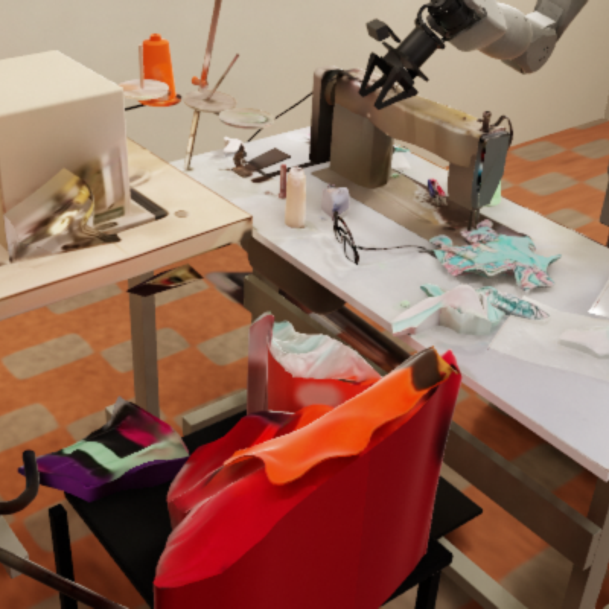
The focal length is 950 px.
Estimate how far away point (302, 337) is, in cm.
166.9
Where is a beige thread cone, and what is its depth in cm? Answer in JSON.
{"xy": [291, 206], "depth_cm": 185.0}
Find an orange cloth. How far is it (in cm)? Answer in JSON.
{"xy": [398, 395], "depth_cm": 131.4}
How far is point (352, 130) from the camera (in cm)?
201.0
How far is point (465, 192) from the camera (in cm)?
179.7
